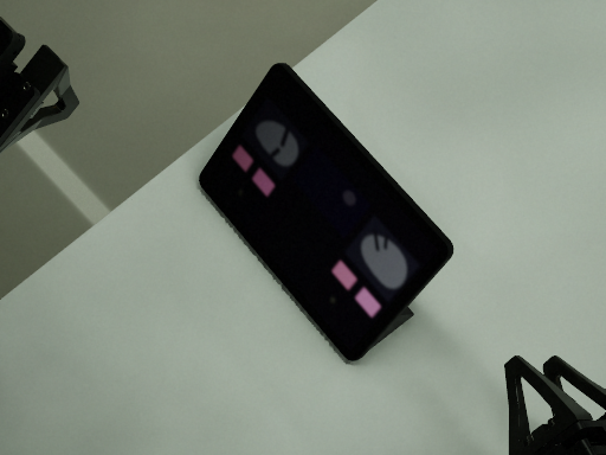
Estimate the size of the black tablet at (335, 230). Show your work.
Real size ~ 23.3 cm
Opposite edges: (234, 121), (413, 315)
Apparent size = sqrt((413 - 234)**2 + (315 - 121)**2) = 264 px
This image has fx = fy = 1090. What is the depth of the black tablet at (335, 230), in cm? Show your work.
Depth = focal length * real size / apparent size = 1090 * 23.3 / 264 = 96.2 cm
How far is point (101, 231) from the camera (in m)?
0.996
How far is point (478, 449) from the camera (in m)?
0.919
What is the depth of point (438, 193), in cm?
101.4
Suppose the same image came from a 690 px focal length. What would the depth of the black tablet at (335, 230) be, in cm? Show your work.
Depth = focal length * real size / apparent size = 690 * 23.3 / 264 = 60.9 cm
